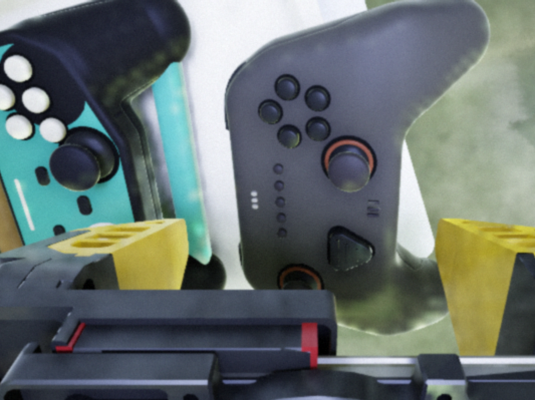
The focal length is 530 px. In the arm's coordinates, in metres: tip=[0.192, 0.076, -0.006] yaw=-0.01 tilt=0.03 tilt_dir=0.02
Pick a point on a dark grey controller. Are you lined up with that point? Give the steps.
Dark grey controller: at (317, 134)
Going straight down, the gripper lands at: (308, 193)
Offset right in the picture ≈ 0.003 m
Offset up in the picture ≈ 0.027 m
Picture right, in the arm's axes = (cos(yaw), sin(yaw)) = (cos(-0.01), sin(-0.01)) = (1.000, -0.010)
Picture up, in the arm's axes = (-sin(yaw), cos(yaw)) = (0.010, 1.000)
Move = offset right * picture right + offset up * picture up = 0.003 * (1.000, -0.010) + 0.027 * (0.010, 1.000) = (0.003, 0.027) m
Goal = tip + move = (0.192, 0.076) + (0.003, 0.027) = (0.195, 0.103) m
Distance to move = sqrt(0.003^2 + 0.027^2) = 0.027 m
Lined up (within 0.02 m)? 0.027 >= 0.02, so no
